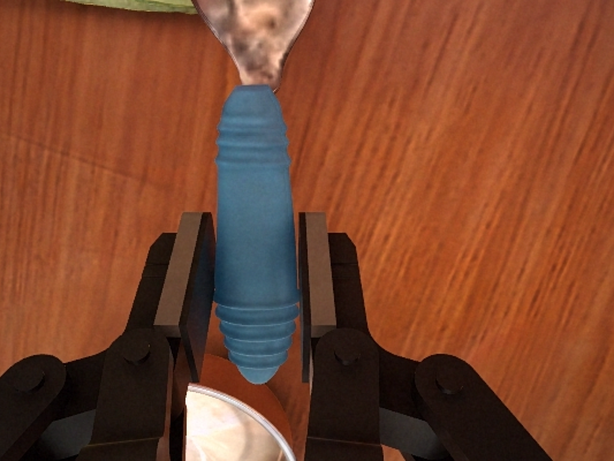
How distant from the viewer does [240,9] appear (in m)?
0.125

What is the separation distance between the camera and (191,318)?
0.354 ft

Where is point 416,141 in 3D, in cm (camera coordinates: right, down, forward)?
(3.8, -3.1, 18.2)

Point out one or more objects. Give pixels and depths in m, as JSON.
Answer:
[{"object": "spoon", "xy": [247, 234], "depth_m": 0.126}]

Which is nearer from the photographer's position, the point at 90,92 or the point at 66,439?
the point at 66,439

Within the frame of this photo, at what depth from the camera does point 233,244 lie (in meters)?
0.127

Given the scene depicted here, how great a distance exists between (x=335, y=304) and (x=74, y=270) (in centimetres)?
13.1

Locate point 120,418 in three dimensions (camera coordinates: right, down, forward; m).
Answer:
(-0.032, 0.032, 0.087)

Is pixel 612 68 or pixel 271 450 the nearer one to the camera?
pixel 612 68

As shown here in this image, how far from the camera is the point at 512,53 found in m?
0.172

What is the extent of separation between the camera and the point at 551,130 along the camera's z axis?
180 mm

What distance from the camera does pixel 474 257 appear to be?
0.645ft

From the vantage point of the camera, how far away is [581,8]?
167mm

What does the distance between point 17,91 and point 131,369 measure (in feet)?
0.429

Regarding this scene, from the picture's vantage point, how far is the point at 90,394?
0.095m

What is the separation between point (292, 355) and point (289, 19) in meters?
0.135

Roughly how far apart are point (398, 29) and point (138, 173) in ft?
0.338

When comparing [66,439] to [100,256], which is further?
[100,256]
